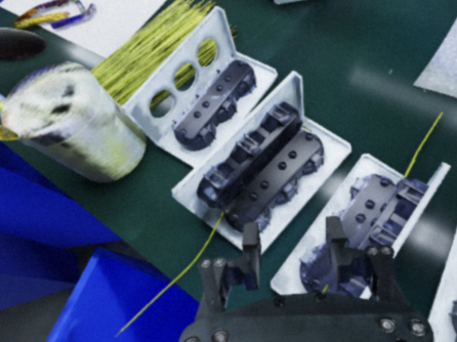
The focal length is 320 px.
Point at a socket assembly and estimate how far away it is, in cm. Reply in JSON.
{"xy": [227, 83], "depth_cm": 43.3}
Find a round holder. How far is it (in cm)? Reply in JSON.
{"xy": [83, 111], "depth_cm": 32.7}
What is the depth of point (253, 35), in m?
0.505
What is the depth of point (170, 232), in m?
0.383
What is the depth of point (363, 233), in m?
0.323
